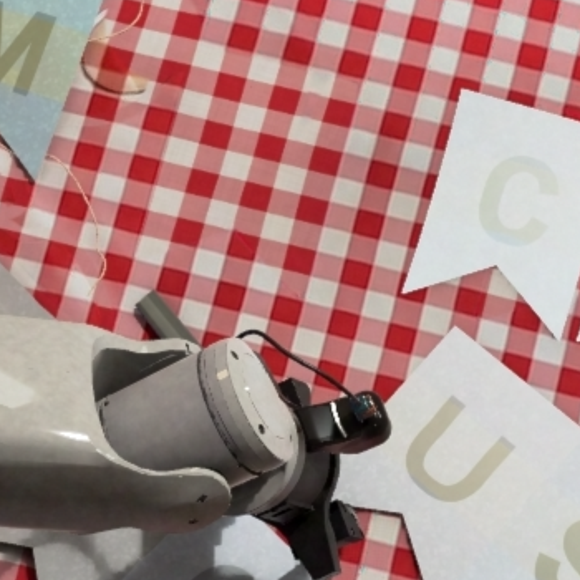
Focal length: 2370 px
Measured from the camera, the farther of the spot at (488, 391) and the spot at (10, 499) is the spot at (488, 391).
The spot at (512, 141) is at a depth of 5.4 ft.
The camera depth at the spot at (551, 474) is 5.2 ft.
distance from the spot at (10, 499) to the spot at (451, 471) is roughly 1.4 ft
The estimated distance from the spot at (575, 131) to the spot at (131, 579) is 1.4 ft.
